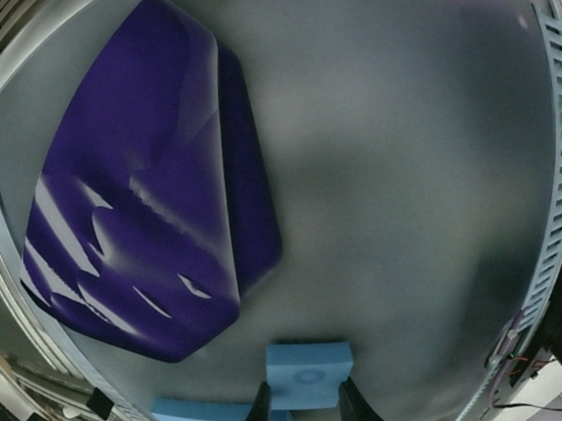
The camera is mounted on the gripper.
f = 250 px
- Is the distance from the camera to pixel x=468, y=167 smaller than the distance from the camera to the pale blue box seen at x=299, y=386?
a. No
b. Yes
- b
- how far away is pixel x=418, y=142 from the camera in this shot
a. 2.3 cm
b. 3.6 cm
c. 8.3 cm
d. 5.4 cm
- c
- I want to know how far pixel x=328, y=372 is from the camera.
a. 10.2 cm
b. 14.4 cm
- a
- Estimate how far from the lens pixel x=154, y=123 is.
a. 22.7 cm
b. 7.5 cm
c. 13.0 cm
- b
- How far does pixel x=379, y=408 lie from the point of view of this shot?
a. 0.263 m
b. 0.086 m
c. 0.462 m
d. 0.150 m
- d
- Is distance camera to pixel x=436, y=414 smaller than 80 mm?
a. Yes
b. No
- b
